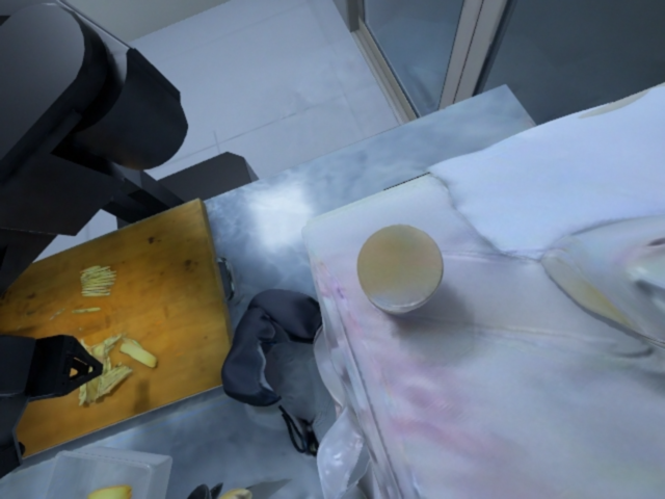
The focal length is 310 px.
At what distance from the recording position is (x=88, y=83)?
219mm

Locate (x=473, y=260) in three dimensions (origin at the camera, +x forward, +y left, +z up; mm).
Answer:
(263, -121, -9)

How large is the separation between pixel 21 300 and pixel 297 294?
22.02 inches

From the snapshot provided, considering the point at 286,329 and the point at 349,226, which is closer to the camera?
the point at 349,226

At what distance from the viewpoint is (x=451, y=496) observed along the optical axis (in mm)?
214

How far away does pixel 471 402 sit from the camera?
23.0cm

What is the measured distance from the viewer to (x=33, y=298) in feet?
1.970

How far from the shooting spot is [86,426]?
507 millimetres

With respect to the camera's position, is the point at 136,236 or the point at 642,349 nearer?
the point at 642,349

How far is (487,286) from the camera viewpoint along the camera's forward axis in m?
0.254

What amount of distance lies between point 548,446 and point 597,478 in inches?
1.28

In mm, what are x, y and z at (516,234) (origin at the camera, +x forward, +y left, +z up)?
(260, -157, 13)

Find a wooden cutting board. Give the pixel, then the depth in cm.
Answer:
(169, 297), 55.7 cm

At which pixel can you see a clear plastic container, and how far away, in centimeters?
(81,473), 48.5 centimeters

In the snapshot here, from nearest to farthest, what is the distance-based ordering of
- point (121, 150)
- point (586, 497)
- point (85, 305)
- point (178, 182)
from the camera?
point (586, 497), point (121, 150), point (85, 305), point (178, 182)

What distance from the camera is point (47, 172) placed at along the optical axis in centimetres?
23.8

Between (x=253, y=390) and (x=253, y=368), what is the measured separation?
3.0cm

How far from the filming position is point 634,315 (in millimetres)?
217

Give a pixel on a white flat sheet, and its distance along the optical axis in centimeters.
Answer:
(561,181), 26.1 centimeters

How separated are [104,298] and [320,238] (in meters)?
0.518
